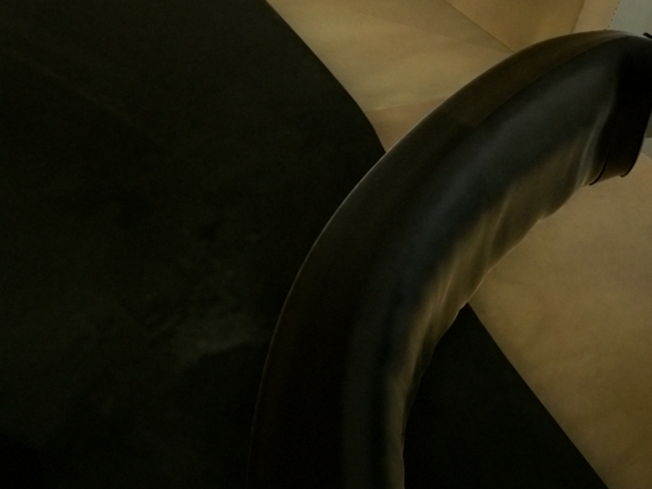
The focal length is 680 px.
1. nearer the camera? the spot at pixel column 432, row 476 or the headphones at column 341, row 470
The headphones at column 341, row 470.
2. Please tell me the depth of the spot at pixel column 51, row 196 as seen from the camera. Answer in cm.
14.9 cm.
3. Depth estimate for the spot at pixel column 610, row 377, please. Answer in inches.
6.1 in.
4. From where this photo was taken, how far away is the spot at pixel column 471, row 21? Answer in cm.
25.7 cm.
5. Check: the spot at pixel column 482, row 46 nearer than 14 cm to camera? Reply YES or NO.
NO.
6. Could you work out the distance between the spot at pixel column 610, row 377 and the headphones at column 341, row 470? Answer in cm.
10.2 cm.
